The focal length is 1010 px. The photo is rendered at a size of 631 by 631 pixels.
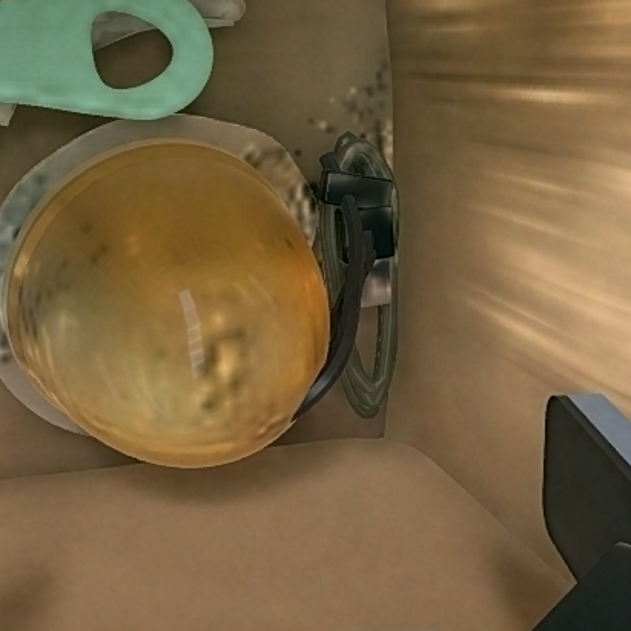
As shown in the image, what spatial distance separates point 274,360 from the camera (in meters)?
0.204

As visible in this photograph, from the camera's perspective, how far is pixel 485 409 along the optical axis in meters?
0.230

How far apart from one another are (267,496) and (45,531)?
0.175 ft

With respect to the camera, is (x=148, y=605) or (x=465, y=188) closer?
(x=148, y=605)

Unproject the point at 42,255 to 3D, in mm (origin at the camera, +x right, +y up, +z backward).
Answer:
(-59, 13, -214)

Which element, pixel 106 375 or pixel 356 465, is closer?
pixel 106 375

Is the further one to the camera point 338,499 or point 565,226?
point 338,499

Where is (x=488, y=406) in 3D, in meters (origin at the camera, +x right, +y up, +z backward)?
(0.039, -0.020, -0.229)

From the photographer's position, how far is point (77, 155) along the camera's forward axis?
0.728 feet

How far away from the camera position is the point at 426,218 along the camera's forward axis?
9.94 inches

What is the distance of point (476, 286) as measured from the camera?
229 mm

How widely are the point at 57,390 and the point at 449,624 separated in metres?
0.094

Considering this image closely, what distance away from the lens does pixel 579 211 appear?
0.189 m

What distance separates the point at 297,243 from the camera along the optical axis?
21.9 centimetres

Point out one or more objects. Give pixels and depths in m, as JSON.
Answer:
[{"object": "black cable", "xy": [363, 171], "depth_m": 0.261}]

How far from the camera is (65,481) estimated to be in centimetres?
25.5

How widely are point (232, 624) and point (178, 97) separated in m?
0.107

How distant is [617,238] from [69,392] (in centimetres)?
11.3
